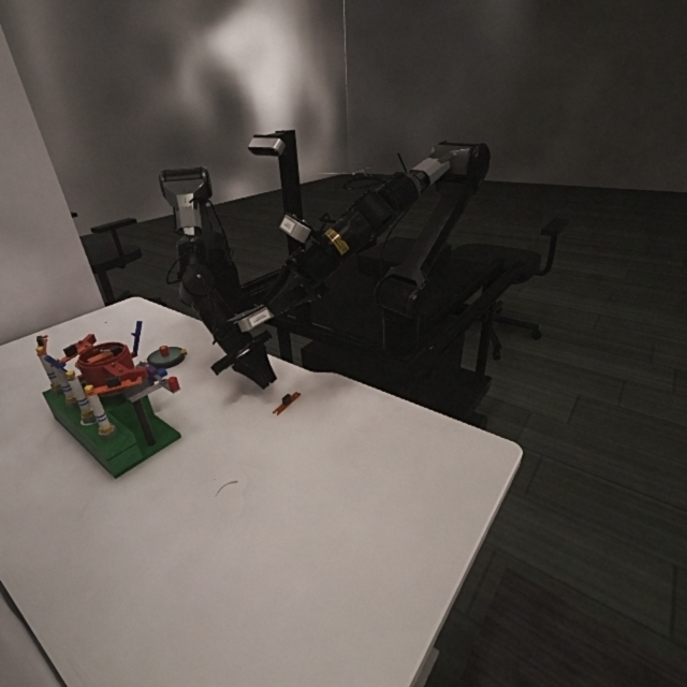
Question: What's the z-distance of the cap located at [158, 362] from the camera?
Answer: About 92.6 centimeters.

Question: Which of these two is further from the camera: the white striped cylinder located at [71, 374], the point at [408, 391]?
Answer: The point at [408, 391] is the farther one.

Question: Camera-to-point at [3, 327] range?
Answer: It's 105.6 centimeters away.

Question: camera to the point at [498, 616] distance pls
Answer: Close to 114.4 centimeters.

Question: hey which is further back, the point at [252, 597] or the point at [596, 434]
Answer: The point at [596, 434] is more distant.

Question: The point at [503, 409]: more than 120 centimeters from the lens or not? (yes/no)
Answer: Yes.

